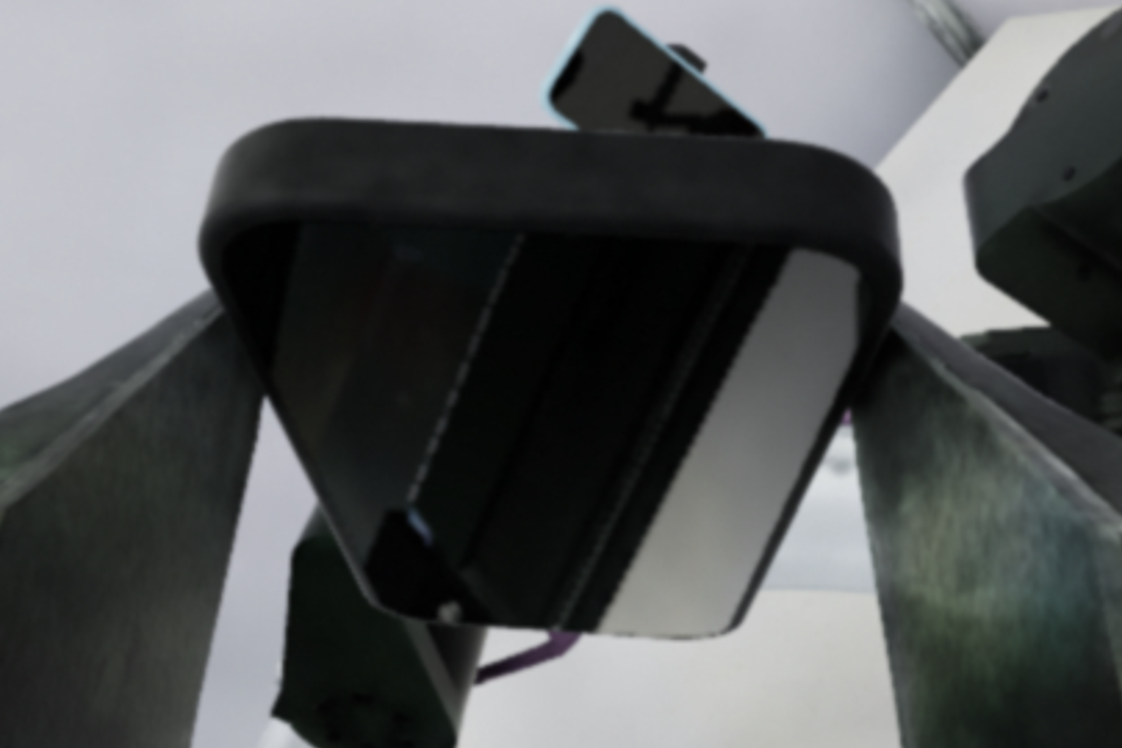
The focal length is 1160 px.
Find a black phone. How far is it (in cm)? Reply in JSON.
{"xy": [536, 472], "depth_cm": 16.8}
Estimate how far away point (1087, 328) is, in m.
0.278
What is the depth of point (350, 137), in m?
0.117
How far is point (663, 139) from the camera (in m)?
0.116
